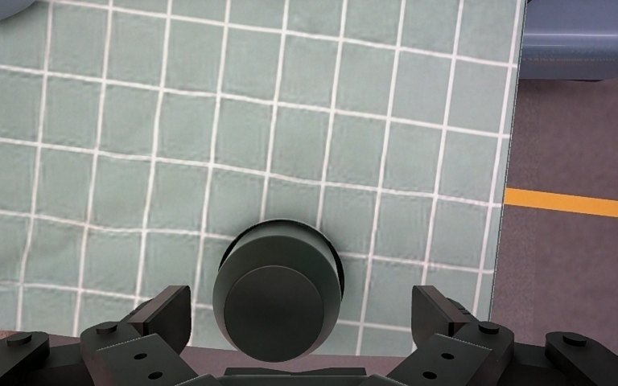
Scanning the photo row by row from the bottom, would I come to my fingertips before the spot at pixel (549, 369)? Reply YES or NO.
NO
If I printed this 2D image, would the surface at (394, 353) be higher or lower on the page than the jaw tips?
lower
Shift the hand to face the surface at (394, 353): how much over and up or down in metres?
right: 0.063m / down: 0.076m
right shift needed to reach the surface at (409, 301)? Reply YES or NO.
YES
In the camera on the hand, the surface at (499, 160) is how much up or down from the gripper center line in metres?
up: 0.060m
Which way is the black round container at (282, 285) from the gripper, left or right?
left
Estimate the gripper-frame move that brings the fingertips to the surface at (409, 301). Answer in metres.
right: 0.073m / down: 0.039m / forward: 0.108m
